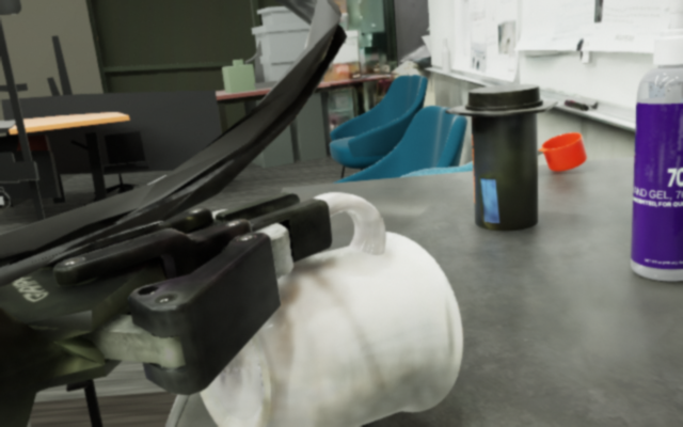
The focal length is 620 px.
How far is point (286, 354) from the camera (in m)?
0.233
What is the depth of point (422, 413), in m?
0.327
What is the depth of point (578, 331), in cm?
39.8
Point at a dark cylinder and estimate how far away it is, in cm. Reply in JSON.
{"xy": [512, 183], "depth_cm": 59.3}
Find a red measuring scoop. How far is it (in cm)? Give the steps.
Pixel: (562, 156)
Edges: (545, 157), (584, 147)
Span in pixels = √((584 - 545)² + (157 - 147)²) = 40 px
True span ≈ 5.1 cm
Distance = focal length × true span / span in pixels = 620 × 5.1 / 40 = 79.0 cm
